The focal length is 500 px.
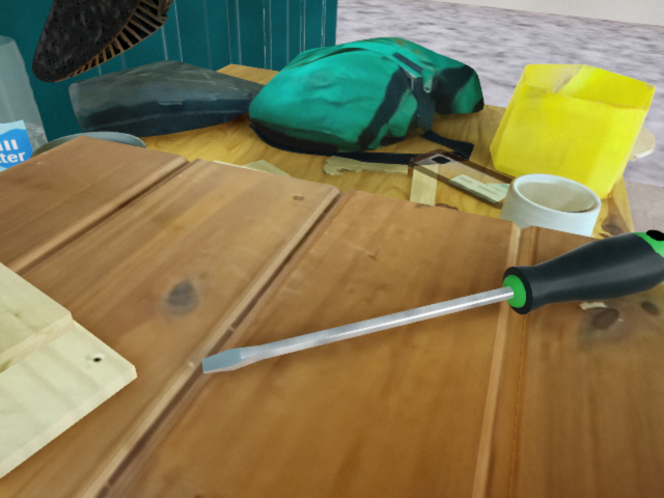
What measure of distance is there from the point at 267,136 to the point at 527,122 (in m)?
0.394

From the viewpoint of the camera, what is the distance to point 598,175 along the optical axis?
0.691 meters

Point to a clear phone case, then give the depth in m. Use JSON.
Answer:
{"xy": [451, 168], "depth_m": 0.765}

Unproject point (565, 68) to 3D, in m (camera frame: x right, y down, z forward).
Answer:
(0.370, -0.285, 0.796)

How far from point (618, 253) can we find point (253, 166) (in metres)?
0.575

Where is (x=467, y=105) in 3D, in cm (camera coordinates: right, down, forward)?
(25.9, -27.5, 96.4)

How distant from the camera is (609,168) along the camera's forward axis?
0.686 m

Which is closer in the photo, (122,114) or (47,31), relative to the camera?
(47,31)

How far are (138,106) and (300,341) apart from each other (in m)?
0.690

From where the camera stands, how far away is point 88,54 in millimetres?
190

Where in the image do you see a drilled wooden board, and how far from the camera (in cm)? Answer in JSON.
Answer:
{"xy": [44, 394], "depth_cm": 19.0}

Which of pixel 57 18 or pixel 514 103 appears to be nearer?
pixel 57 18

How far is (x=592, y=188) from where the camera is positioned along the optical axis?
702 millimetres

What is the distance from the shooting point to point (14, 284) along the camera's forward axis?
22.7cm

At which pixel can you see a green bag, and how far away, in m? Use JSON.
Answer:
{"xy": [346, 83], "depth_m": 0.770}

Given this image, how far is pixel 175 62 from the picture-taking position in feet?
3.278

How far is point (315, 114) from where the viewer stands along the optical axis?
78.0cm

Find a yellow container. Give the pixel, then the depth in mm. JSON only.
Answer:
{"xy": [550, 110], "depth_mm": 680}

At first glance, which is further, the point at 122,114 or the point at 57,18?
the point at 122,114

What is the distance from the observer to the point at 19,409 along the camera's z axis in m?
0.184

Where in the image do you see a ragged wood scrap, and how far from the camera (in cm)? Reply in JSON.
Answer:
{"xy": [357, 167], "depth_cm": 75.6}

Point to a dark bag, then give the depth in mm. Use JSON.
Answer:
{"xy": [185, 108], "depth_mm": 818}

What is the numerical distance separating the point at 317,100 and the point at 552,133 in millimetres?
342
